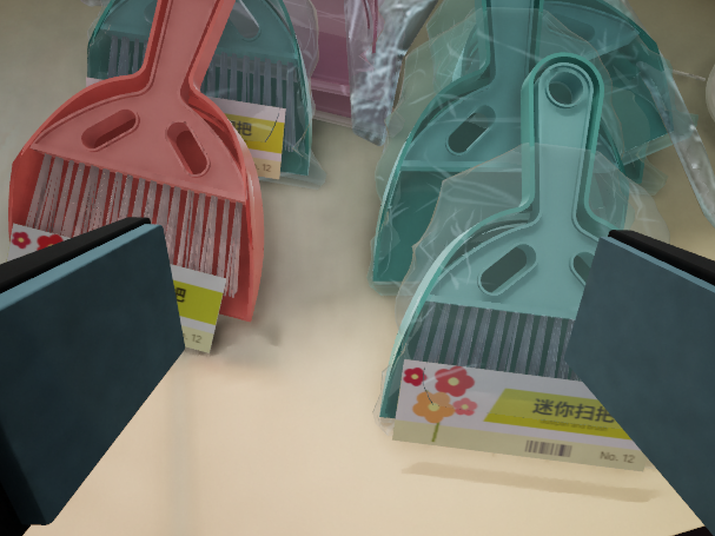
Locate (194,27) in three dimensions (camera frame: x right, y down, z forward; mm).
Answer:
(-85, -126, 188)

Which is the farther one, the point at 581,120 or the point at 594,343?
the point at 581,120

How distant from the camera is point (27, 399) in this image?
41mm

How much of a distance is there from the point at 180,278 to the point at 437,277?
13.0 cm

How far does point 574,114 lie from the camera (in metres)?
0.178

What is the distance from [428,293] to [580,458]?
106 millimetres

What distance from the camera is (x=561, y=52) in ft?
0.587

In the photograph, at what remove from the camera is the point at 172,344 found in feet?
0.240

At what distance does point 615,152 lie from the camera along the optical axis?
190mm

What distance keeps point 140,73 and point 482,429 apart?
0.244m

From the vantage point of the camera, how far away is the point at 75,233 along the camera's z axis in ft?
0.617

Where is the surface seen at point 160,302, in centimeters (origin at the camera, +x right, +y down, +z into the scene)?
(-3.8, 0.7, 6.8)

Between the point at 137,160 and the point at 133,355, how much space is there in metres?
0.158

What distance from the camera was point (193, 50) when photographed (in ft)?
0.608

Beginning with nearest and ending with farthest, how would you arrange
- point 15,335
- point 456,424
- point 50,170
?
point 15,335 < point 456,424 < point 50,170

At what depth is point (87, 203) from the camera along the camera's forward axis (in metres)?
0.189

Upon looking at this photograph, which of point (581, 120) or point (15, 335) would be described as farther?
point (581, 120)
